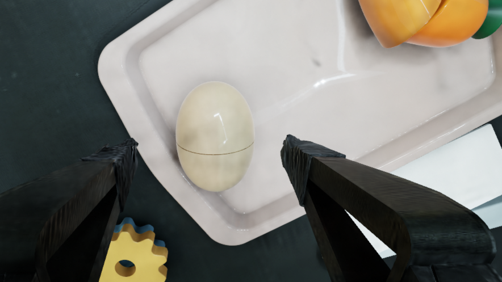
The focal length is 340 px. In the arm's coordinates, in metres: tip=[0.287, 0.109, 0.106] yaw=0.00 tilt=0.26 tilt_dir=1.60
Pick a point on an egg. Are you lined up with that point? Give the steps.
Egg: at (205, 118)
Where the gripper would land: (210, 134)
Error right in the picture ≈ -0.002 m
Error up in the picture ≈ 0.008 m
Picture right, in the arm's axes = (cos(yaw), sin(yaw)) = (cos(0.00), sin(0.00)) = (1.000, 0.000)
Picture up, in the arm's axes = (-sin(yaw), cos(yaw)) = (0.000, 1.000)
Move = error right × picture right + error up × picture up = -0.002 × (1.000, 0.000) + 0.008 × (0.000, 1.000) = (-0.002, 0.008) m
New position = tip + move = (0.287, 0.109) + (-0.002, 0.008) = (0.285, 0.117) m
Length of the move = √((-0.002)² + 0.008²) = 0.008 m
Lined up (within 0.02 m)? 0.008 < 0.02, so yes
